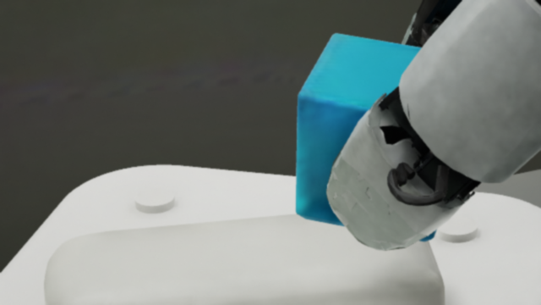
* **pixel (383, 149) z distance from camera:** 53cm
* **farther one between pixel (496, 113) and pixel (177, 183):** Pixel (177, 183)
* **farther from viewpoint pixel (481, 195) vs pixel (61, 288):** Pixel (481, 195)
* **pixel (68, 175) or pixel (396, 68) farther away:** Pixel (68, 175)
